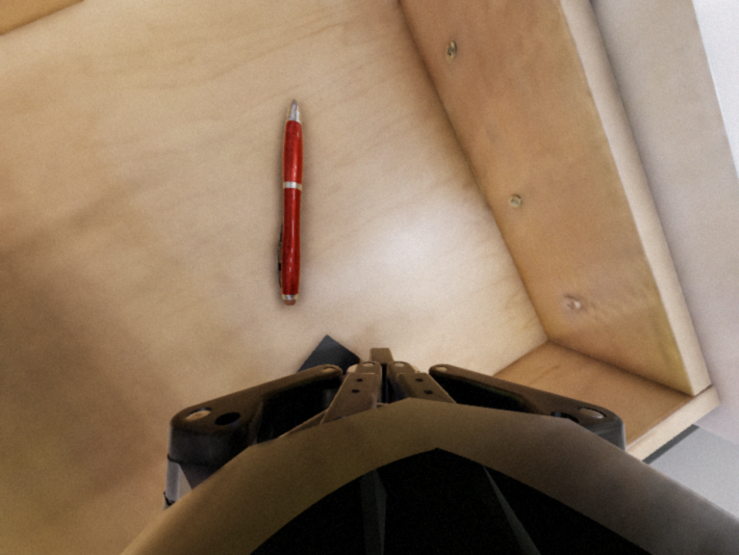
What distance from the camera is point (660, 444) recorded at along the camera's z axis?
0.115 metres

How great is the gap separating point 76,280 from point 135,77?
5.25 inches

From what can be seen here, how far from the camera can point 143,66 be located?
0.452 ft

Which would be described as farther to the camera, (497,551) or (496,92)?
(496,92)

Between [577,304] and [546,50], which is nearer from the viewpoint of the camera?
[546,50]

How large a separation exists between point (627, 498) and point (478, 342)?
7.79 inches

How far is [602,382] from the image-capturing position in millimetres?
145

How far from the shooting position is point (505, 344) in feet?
0.629

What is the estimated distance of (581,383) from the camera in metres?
0.151

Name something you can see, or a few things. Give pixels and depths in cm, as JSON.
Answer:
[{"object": "red pen", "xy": [293, 260], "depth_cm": 14.9}]

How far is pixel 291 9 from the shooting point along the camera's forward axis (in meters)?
0.146

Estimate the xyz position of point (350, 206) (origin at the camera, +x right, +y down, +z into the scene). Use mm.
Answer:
(-14, -52, 163)

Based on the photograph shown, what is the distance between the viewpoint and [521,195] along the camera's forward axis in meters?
0.146

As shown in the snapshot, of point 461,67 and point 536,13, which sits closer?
point 536,13

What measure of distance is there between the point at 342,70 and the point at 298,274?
14.4cm

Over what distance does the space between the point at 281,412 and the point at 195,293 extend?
123mm

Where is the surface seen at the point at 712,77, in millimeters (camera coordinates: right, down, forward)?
(114, -67, 74)

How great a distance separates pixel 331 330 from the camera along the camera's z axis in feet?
0.556
